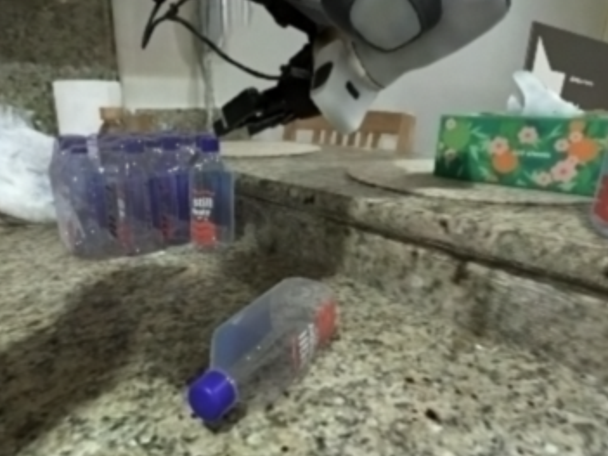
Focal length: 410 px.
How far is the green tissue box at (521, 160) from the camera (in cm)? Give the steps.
True span ≈ 9.0 cm
Endpoints: (518, 186), (527, 116)
Apparent span = √((527 - 518)² + (186 - 116)²) = 71 px
Distance from the camera = focal length × true span / apparent span = 410 × 9.0 / 71 = 52.0 cm
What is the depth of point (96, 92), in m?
0.910
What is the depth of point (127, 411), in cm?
32.1
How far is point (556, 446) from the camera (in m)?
0.286
